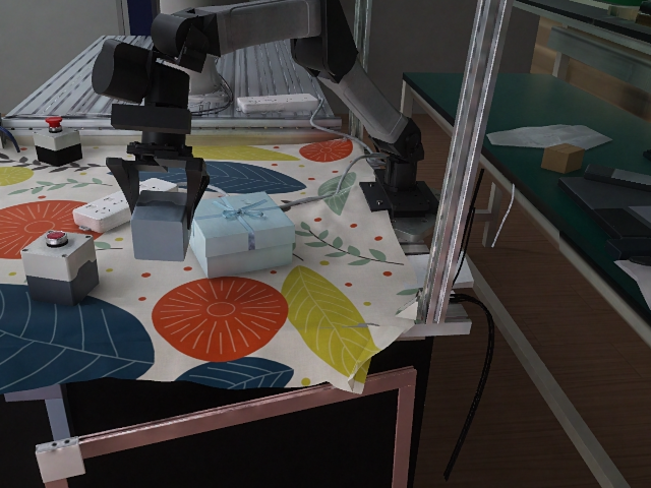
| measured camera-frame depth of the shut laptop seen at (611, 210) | 47.9 inches |
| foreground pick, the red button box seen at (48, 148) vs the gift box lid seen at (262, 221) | the gift box lid |
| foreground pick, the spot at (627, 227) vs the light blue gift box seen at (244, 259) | the light blue gift box seen at (244, 259) |
